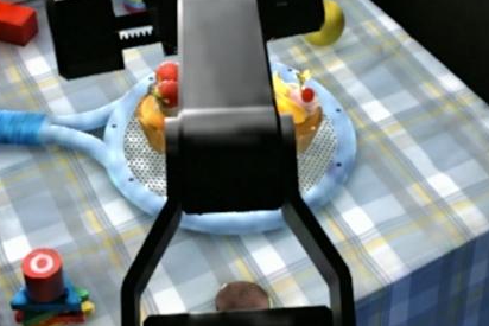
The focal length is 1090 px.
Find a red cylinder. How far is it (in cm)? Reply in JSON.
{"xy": [39, 272], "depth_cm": 80.7}
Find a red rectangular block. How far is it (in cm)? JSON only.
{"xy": [21, 30], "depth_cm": 110.0}
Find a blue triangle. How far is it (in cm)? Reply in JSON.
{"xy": [65, 305], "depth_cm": 82.1}
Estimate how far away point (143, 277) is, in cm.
39.5
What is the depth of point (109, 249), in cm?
90.5
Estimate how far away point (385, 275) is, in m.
0.890
